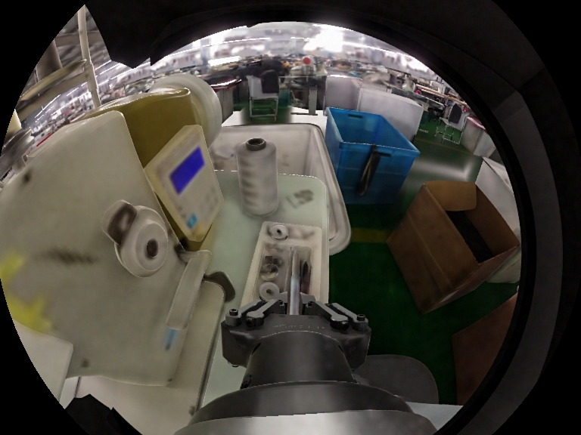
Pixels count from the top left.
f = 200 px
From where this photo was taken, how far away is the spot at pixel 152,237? 4.6 in.
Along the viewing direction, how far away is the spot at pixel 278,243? 11.3 in.
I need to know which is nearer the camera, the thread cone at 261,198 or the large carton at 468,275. The thread cone.
